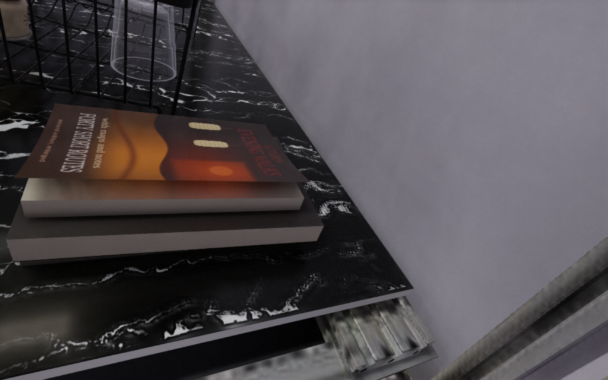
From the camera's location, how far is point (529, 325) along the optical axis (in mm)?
211

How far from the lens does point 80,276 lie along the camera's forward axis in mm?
228

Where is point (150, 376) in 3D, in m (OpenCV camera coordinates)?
(-0.111, 0.135, 0.233)

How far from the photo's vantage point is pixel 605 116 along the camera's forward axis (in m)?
0.21

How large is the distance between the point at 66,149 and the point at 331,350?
0.860 ft

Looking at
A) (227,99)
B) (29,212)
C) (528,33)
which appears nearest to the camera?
(29,212)

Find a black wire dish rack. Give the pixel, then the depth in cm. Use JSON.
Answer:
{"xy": [189, 34], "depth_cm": 35.0}

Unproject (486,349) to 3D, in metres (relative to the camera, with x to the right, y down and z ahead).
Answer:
(0.132, 0.116, 0.235)

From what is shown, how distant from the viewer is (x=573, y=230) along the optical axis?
0.757ft

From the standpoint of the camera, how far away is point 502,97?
0.27 meters

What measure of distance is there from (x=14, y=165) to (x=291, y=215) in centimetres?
25.0

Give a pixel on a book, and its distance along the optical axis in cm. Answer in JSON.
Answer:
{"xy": [259, 177], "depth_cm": 26.8}

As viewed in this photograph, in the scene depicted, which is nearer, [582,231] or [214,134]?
[582,231]

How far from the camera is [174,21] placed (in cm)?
76.5

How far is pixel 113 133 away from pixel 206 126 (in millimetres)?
87

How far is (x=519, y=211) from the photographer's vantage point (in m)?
0.26

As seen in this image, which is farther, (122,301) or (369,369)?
(369,369)

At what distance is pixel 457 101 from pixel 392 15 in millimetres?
147

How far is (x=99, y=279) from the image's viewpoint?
0.23 metres
